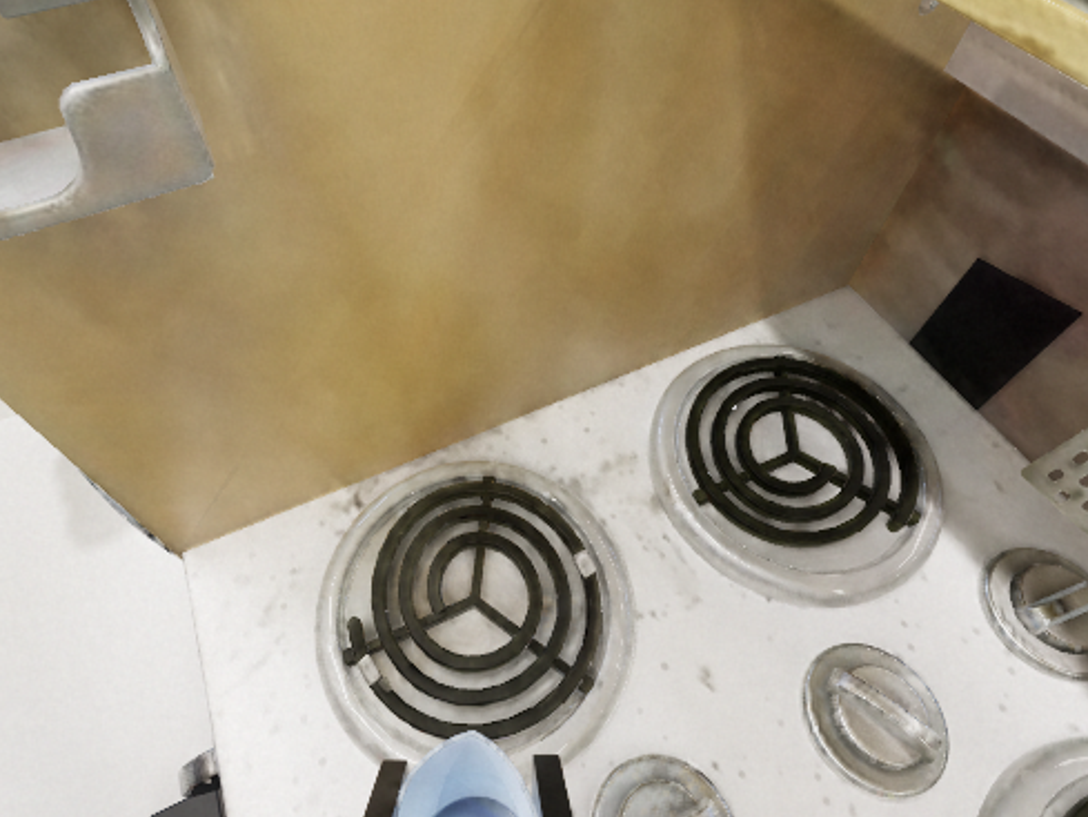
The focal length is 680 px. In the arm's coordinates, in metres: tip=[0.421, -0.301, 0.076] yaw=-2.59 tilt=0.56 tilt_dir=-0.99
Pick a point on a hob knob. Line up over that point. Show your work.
Hob knob: at (1080, 611)
Spot straight below the gripper: (477, 810)
Gap right in the image ≈ 0.240 m
Gap up in the image ≈ 0.067 m
Image right, in the arm's axes = (cos(yaw), sin(yaw)) = (cos(-2.59), sin(-2.59)) = (-0.852, -0.524)
Image up, in the arm's axes = (-sin(yaw), cos(yaw)) = (0.524, -0.852)
Move = gap right × image right + gap up × image up = 0.240 × (-0.852, -0.524) + 0.067 × (0.524, -0.852) = (-0.169, -0.183) m
New position = tip + move = (0.421, -0.301) + (-0.169, -0.183) = (0.252, -0.484) m
Length of the move = √((-0.169)² + (-0.183)²) = 0.249 m
Lined up already (within 0.02 m)? 0.249 ≥ 0.02, so no
